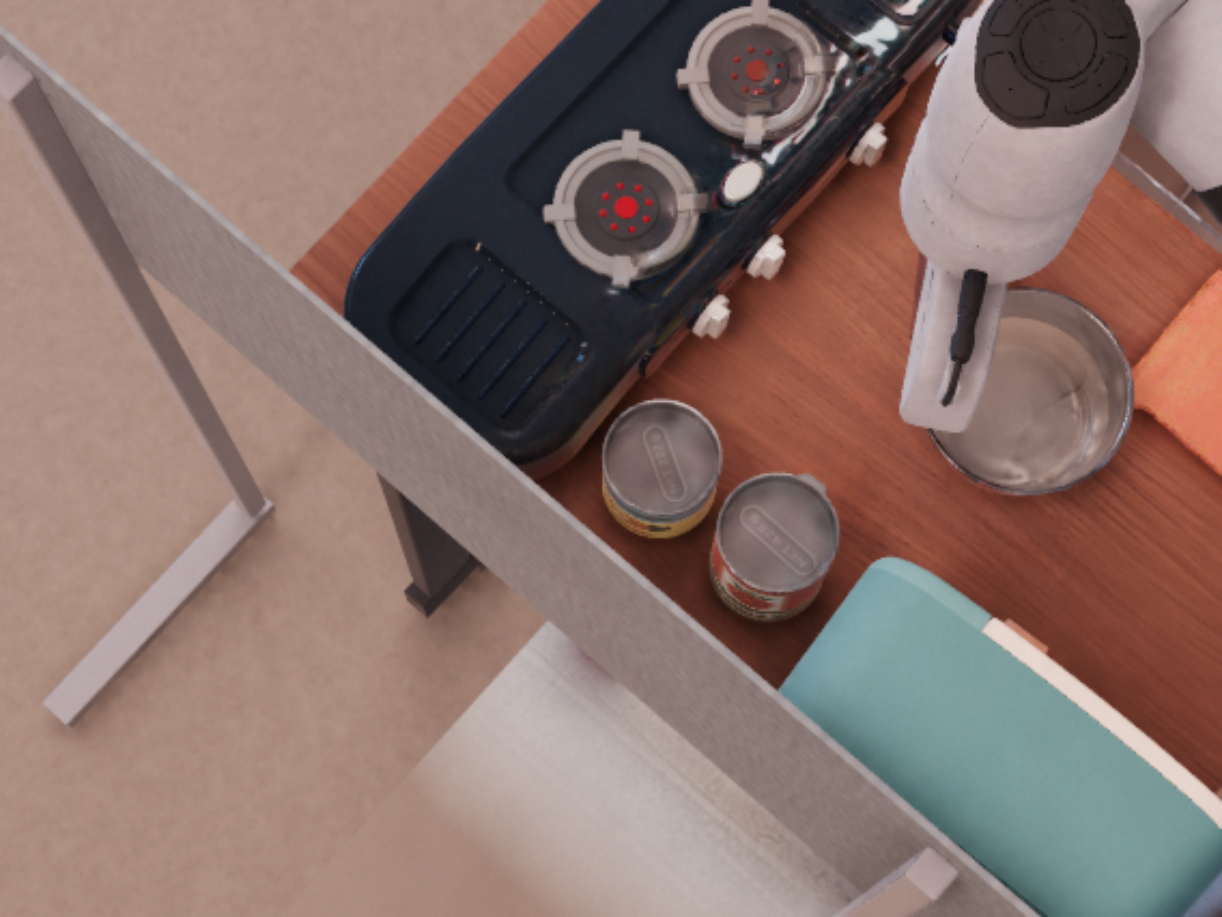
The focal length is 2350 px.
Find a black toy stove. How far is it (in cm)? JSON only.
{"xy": [603, 132], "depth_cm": 133.6}
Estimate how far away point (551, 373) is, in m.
1.307
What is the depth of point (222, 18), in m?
2.166
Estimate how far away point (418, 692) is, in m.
2.041
